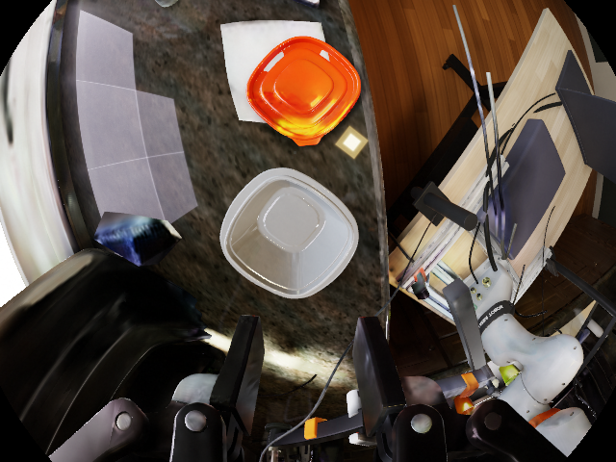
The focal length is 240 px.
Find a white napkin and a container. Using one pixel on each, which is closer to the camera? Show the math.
White napkin: pixel (239, 63), depth ≈ 29.4 cm
Container: pixel (277, 234), depth ≈ 39.6 cm
Depths: 29.4 < 39.6
Closer: white napkin
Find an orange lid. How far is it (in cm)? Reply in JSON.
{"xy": [316, 88], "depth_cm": 30.6}
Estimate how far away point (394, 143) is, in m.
1.202
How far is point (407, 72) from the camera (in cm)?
104.8
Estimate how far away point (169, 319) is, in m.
0.437
